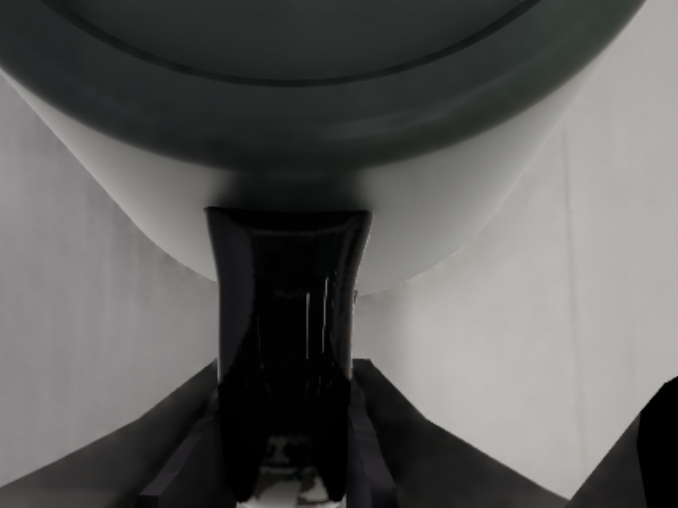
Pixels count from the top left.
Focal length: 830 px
Taking depth into account, the spot at (667, 202) and the spot at (677, 146) are 0.5 inches apart.
The spot at (643, 278) appears at a camera distance of 6.7 inches.
The spot at (213, 450) sits 3.7 inches from the camera.
The range from the camera to the spot at (515, 316) is 6.7 inches.
The spot at (521, 438) is at a depth of 6.7 inches.
A string stretched from the spot at (643, 278) to the spot at (213, 450) would measure 4.3 inches.
The picture puts the spot at (667, 202) at a depth of 6.7 inches.
